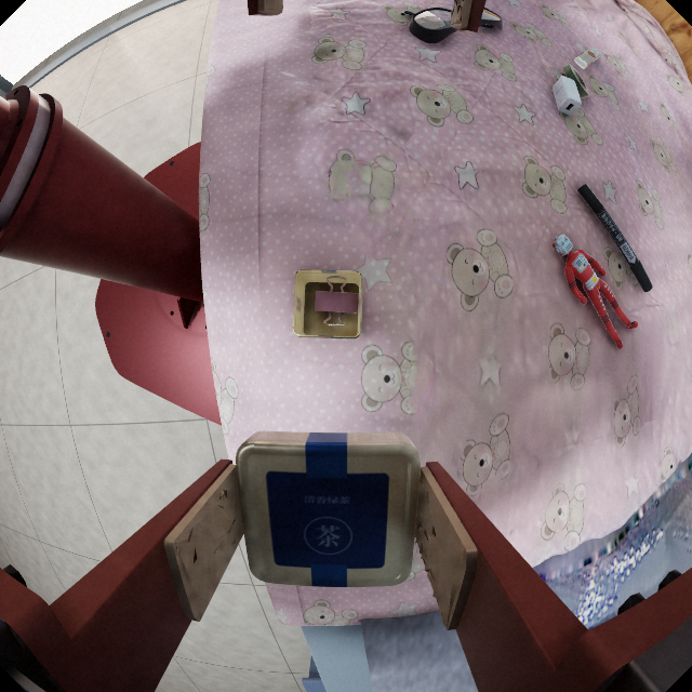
### Could you check if the black glasses at column 434, row 25 is closer to the camera than 6 in? (Y/N)
N.

### How far away does pixel column 195, row 457 sit from the point where this was shot, in inches?
33.0 in.

### closer to camera: the black marker pen at column 606, row 218 or pixel column 488, row 543?
Pixel column 488, row 543.

### What distance is the white charger at column 570, row 96 from the camera at, in inches?
8.8 in.

### What is the distance between the camera and pixel column 428, row 407, in inches?
10.3 in.

### Distance, the white charger at column 570, row 96 to pixel column 262, row 78, in inches?
13.5 in.

